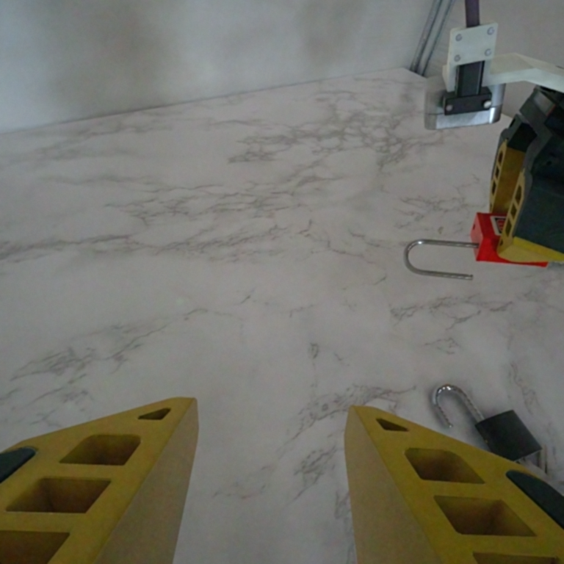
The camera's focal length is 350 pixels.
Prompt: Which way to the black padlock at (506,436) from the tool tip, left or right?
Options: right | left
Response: right

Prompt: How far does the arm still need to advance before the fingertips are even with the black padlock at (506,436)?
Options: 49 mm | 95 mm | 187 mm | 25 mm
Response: 95 mm

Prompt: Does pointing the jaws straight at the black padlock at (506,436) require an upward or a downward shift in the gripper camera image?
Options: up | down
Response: down

